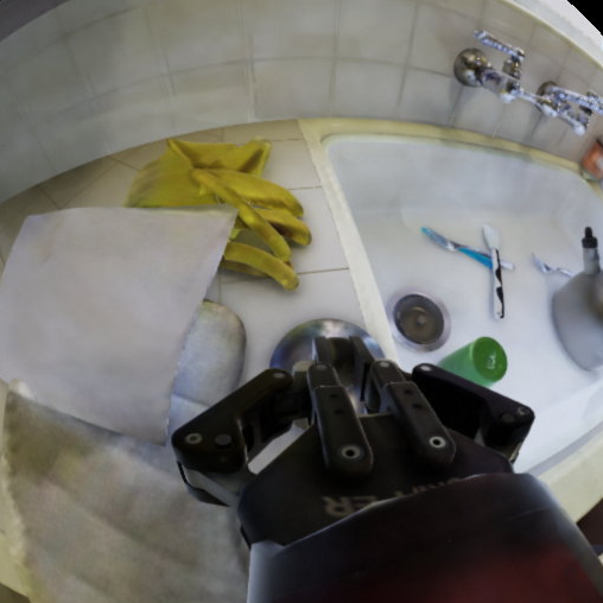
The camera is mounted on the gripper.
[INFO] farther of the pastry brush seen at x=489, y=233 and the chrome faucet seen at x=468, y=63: The pastry brush.
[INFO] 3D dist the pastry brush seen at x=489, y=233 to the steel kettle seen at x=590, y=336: 28.7 cm.
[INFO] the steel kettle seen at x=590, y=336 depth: 33.9 cm.
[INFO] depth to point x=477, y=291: 45.9 cm.
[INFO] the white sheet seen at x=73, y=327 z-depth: 17.5 cm.
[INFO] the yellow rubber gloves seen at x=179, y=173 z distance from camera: 24.6 cm.
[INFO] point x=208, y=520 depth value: 13.1 cm.
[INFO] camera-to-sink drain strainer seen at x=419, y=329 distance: 44.5 cm.
